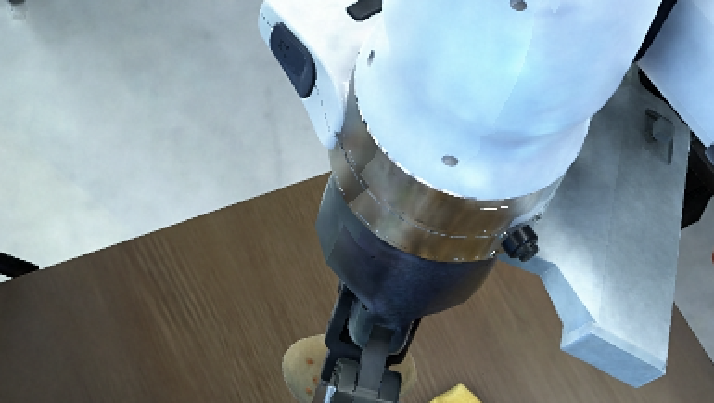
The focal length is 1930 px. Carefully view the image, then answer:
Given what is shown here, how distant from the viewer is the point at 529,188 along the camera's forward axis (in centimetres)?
67.6

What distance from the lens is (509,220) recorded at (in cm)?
69.4

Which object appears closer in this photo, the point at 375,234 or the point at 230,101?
the point at 375,234

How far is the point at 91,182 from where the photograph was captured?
2106 mm

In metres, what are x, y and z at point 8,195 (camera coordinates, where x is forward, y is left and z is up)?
(2.098, 0.376, 0.006)

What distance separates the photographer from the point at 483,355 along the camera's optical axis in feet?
3.623

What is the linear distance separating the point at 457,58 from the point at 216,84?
62.47 inches

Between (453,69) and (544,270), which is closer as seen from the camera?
(453,69)

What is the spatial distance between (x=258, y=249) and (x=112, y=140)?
1016mm

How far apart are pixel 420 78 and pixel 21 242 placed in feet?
4.832

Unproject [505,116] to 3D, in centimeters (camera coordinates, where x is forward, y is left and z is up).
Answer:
(63.1, -4.9, 2.8)

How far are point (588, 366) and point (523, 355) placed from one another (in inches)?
1.49

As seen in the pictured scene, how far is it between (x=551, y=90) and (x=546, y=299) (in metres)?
0.519

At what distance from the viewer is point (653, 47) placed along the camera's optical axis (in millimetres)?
666

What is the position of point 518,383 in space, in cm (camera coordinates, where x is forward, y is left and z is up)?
(109.2, -9.2, -10.3)

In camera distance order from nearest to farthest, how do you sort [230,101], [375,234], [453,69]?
[453,69] → [375,234] → [230,101]

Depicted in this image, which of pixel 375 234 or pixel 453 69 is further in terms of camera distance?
pixel 375 234

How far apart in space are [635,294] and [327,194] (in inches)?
4.97

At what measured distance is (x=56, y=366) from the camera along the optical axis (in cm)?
110.7

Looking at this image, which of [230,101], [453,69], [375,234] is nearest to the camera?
[453,69]

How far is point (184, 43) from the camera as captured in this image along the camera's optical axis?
223.1 centimetres

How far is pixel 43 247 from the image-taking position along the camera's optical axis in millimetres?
2053

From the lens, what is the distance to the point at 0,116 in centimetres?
217.0
